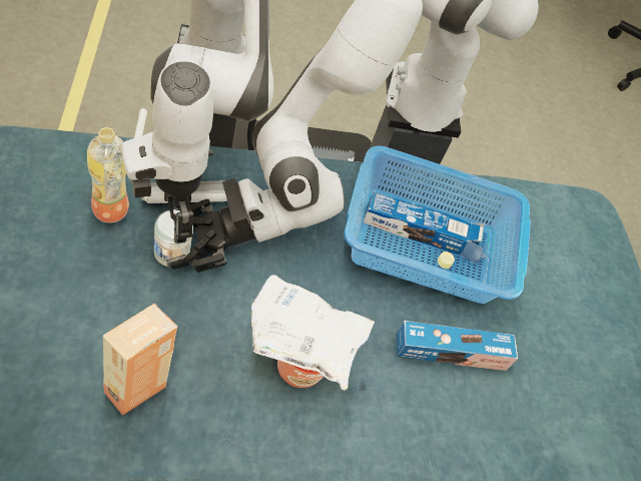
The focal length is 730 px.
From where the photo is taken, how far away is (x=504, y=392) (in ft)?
4.423

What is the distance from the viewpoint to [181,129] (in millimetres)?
1049

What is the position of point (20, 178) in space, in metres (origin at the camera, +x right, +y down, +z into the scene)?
(-0.573, -0.118, 1.397)

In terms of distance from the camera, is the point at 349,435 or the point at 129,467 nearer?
the point at 129,467

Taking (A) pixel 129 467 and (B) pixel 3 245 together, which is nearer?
(A) pixel 129 467

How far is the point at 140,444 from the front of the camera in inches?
45.66

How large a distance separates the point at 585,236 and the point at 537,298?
22.7 cm

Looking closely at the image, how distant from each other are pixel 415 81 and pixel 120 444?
0.976m

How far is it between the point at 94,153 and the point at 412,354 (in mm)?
659

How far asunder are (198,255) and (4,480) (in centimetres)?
48.4

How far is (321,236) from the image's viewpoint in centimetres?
146.5

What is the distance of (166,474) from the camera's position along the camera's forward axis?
1.142 metres

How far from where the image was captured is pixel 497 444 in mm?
1286

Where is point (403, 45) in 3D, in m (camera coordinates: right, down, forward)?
(0.127, -0.300, 1.127)

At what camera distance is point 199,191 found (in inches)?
56.03

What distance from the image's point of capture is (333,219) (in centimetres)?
149.5

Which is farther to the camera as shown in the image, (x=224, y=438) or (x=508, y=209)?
(x=508, y=209)
